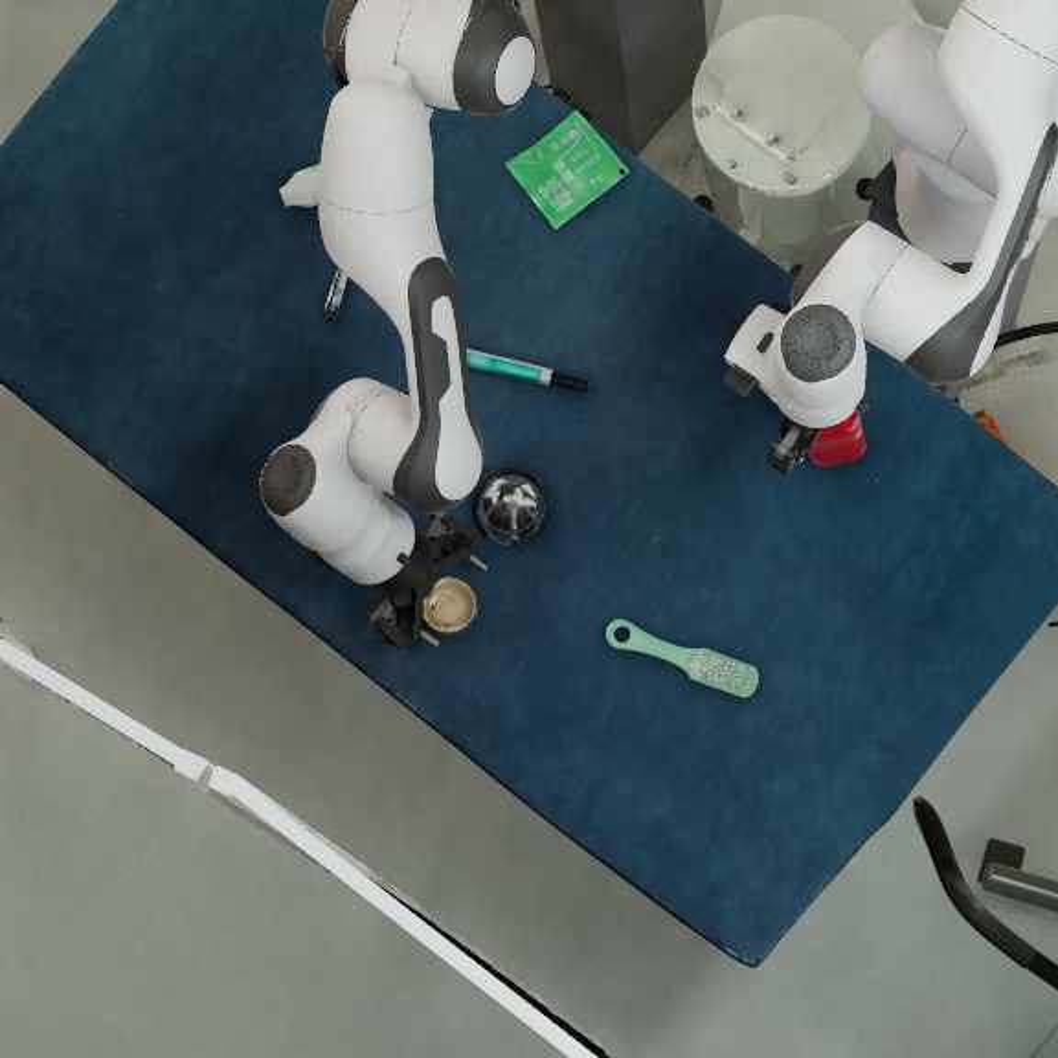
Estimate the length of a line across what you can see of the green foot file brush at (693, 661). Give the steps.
Real size ~ 16.8 cm
Edge pixels: (606, 629), (756, 685)
Size in the image = sqrt((756 - 606)**2 + (685 - 629)**2) = 160 px
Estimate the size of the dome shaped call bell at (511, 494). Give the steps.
Real size ~ 8.5 cm
Edge pixels: (511, 466), (511, 546)
Size in the image = 546 - 466 = 80 px
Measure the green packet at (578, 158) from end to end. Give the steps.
Real size ~ 9.9 cm
Edge pixels: (531, 196), (604, 139)
Size in the image = sqrt((604 - 531)**2 + (196 - 139)**2) = 93 px
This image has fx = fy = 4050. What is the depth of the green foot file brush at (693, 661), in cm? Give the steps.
Depth = focal length * real size / size in the image = 4050 * 16.8 / 160 = 425.2 cm
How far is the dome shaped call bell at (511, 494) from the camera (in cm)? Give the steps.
Depth = focal length * real size / size in the image = 4050 * 8.5 / 80 = 430.3 cm
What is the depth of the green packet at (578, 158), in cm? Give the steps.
Depth = focal length * real size / size in the image = 4050 * 9.9 / 93 = 431.1 cm
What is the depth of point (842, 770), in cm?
423.6
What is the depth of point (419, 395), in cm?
392.0
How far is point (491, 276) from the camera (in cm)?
432.1
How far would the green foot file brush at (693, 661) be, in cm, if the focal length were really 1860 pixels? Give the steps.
Depth = focal length * real size / size in the image = 1860 * 16.8 / 160 = 195.3 cm
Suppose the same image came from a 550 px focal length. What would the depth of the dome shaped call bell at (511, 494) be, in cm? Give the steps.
Depth = focal length * real size / size in the image = 550 * 8.5 / 80 = 58.4 cm
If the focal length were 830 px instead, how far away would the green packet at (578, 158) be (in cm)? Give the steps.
Depth = focal length * real size / size in the image = 830 * 9.9 / 93 = 88.4 cm
